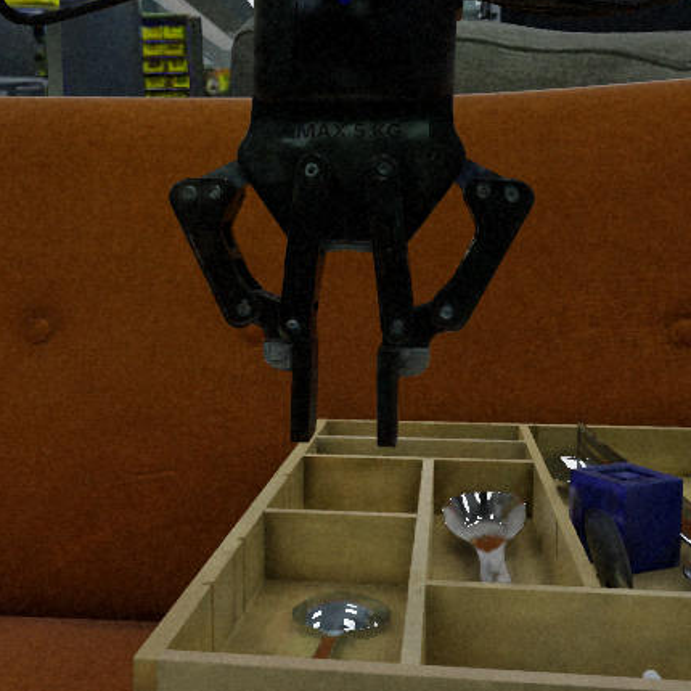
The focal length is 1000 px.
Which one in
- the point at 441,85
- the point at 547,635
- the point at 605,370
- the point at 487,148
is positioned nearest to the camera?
the point at 441,85

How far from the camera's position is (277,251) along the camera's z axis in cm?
83.3

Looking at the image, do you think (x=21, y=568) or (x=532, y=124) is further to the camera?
(x=532, y=124)

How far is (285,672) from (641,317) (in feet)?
1.823

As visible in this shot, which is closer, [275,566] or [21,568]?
[275,566]

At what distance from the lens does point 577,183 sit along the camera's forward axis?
0.842 meters

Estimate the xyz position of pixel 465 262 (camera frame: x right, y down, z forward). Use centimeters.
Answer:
(4.3, -3.0, 35.9)

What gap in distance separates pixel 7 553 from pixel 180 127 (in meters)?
0.405

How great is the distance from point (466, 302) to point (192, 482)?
466 millimetres

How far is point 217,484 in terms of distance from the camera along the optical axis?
2.549 feet

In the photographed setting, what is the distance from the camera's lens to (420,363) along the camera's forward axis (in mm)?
370

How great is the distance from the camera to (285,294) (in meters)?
0.366

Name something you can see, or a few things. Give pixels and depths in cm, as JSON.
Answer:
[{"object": "silver soup spoon", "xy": [494, 519], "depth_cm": 57.3}, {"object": "small round spoon", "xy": [362, 616], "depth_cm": 42.1}]

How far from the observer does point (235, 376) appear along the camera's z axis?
0.791 metres

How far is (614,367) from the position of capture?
77.3 cm

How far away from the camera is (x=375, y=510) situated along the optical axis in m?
0.613

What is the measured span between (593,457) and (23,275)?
507mm

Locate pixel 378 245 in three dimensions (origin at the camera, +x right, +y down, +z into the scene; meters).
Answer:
(0.012, -0.036, 0.358)
